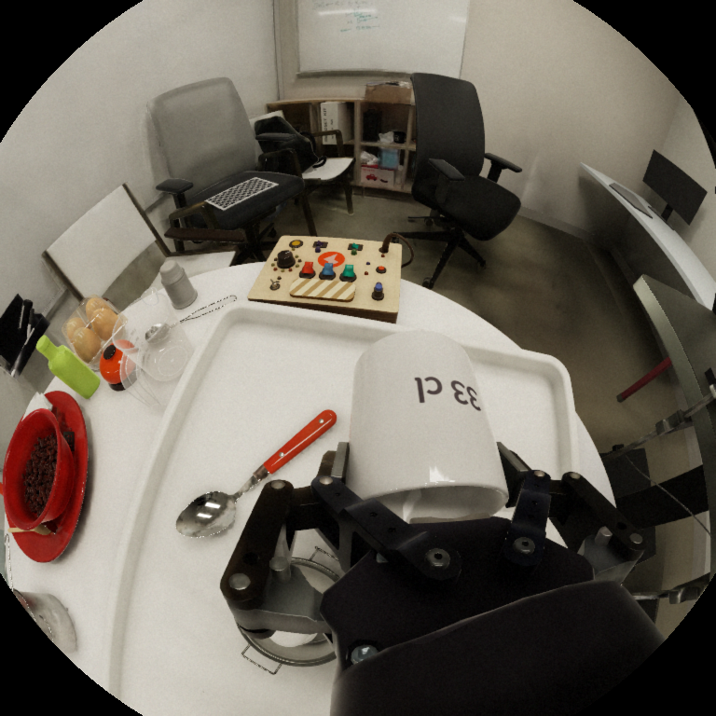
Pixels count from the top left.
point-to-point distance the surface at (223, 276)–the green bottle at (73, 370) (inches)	10.8
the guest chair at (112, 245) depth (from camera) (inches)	30.5
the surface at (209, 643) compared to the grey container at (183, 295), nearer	surface at (209, 643)
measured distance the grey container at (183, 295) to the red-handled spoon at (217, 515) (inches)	12.0
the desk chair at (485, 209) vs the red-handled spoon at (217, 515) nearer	red-handled spoon
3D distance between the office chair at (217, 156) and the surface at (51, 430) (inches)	55.6
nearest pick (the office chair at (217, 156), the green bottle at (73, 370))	green bottle
